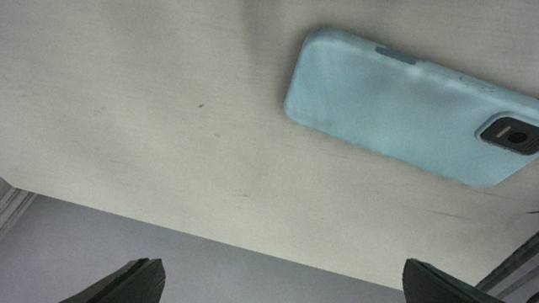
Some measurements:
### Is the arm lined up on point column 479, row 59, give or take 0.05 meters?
No

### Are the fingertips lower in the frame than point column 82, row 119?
Yes

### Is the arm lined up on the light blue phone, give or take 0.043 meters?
No

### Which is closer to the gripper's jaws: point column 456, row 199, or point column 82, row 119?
Point column 456, row 199

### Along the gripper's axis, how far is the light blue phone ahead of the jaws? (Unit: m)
0.102 meters

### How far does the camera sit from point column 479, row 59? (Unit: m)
0.189 meters

